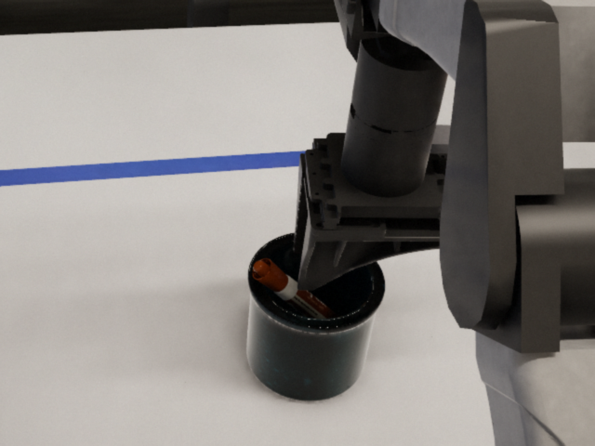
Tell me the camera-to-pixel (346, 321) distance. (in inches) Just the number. 30.6
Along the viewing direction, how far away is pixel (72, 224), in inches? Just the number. 37.9
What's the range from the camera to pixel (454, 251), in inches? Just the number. 16.8
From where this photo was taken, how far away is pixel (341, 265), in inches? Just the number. 29.8
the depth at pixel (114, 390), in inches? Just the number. 32.6
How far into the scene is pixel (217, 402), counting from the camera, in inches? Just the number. 32.6
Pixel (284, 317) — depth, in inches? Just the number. 30.5
